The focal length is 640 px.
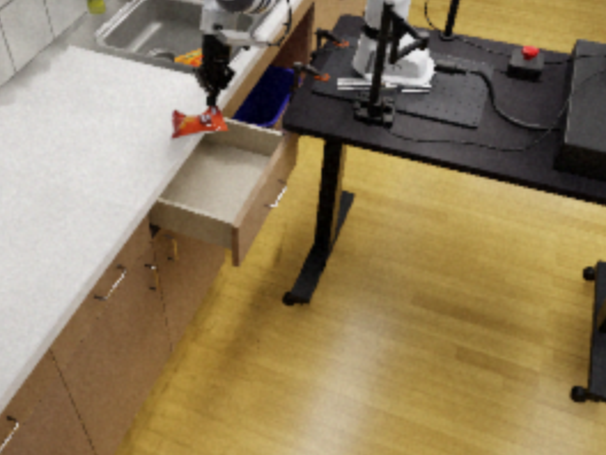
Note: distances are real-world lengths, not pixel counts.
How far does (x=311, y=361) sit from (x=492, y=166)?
0.97 metres

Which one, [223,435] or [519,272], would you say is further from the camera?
[519,272]

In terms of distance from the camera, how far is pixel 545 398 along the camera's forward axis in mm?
2212

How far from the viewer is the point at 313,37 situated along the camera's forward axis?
2.70m

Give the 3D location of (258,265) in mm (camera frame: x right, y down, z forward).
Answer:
(-185, 148, 2514)

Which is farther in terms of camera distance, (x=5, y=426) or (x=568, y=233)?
(x=568, y=233)

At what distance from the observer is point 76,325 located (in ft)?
4.67

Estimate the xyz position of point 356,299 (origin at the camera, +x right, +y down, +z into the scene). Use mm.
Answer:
(190, 269, 2433)

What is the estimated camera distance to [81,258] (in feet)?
4.55

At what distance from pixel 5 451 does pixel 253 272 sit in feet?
4.31

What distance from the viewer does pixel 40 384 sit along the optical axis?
1.34 metres

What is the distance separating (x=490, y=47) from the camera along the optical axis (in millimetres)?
1998

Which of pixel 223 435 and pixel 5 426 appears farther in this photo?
pixel 223 435

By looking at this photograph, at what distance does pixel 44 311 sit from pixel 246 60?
101.2cm

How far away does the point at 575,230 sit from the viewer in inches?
107.87

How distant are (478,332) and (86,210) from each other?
1.50m

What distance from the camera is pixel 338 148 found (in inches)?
81.72

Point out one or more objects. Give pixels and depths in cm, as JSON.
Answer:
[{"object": "red snack bag", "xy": [216, 120], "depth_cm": 157.3}]
